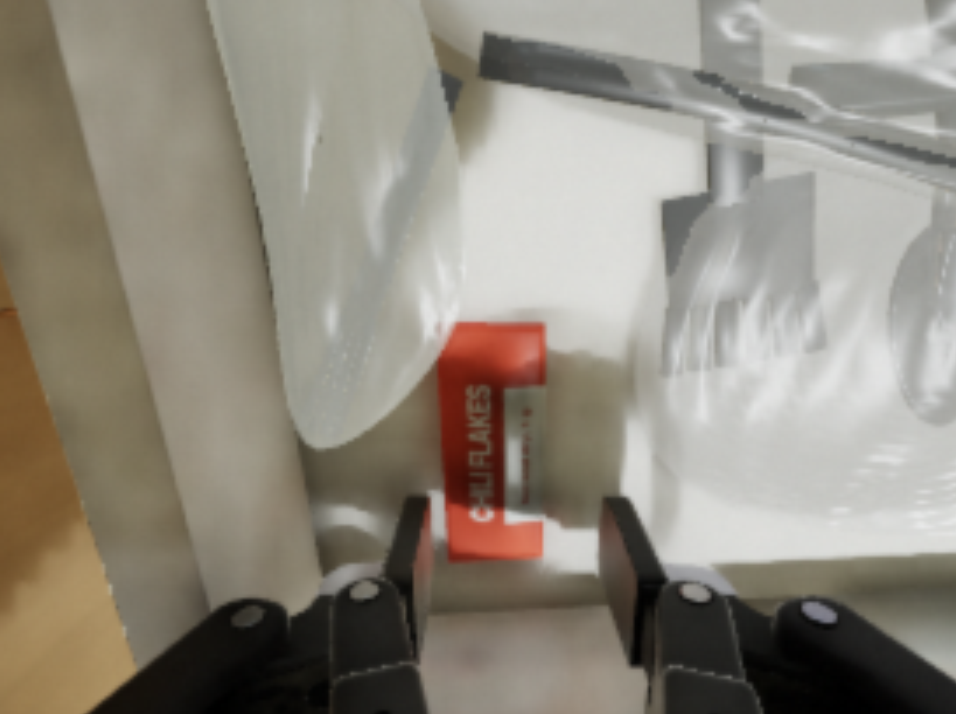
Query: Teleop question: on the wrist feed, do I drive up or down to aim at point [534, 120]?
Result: Looks like up.
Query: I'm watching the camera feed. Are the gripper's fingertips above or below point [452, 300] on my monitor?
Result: The gripper's fingertips appear below point [452, 300] in the photo.
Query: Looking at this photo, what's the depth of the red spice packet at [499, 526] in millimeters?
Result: Looks like 146 mm.
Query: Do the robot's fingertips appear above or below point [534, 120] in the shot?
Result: In the shot, the robot's fingertips are below point [534, 120].
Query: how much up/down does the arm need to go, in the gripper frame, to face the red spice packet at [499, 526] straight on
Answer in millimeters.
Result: 4 mm down.
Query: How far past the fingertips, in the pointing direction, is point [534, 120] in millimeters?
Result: About 8 mm along the axis.
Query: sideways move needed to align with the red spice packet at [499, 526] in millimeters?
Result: Estimate: 4 mm to the left.
